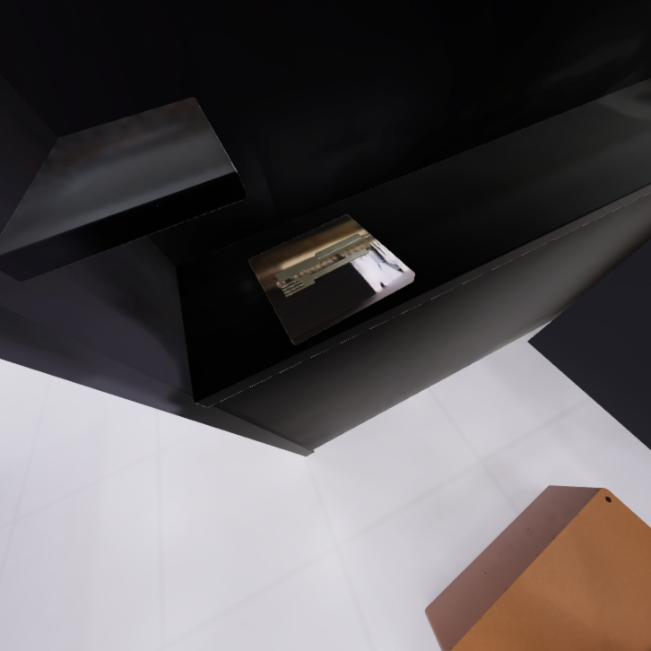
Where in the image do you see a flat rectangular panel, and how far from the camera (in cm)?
[344,289], 31.2 cm

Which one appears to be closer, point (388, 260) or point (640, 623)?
point (388, 260)

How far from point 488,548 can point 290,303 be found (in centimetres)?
95.6

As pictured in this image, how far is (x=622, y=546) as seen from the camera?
0.541 metres

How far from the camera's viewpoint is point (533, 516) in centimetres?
68.9

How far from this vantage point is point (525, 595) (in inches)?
20.70

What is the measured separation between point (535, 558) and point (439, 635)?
28.9cm

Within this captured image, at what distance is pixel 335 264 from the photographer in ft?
1.096

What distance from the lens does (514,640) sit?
497 millimetres

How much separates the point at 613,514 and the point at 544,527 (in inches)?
6.00

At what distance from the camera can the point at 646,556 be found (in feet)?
1.735

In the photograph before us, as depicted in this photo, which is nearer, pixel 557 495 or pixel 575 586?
pixel 575 586

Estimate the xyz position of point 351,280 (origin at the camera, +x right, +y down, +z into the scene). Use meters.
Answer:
(0.033, -0.075, 0.318)

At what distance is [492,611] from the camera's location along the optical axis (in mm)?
521

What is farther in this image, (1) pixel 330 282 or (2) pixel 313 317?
(1) pixel 330 282

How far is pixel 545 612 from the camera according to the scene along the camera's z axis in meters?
0.510

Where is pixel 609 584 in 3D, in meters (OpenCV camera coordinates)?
(0.621, 0.549, 0.517)

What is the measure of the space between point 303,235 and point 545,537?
914 mm
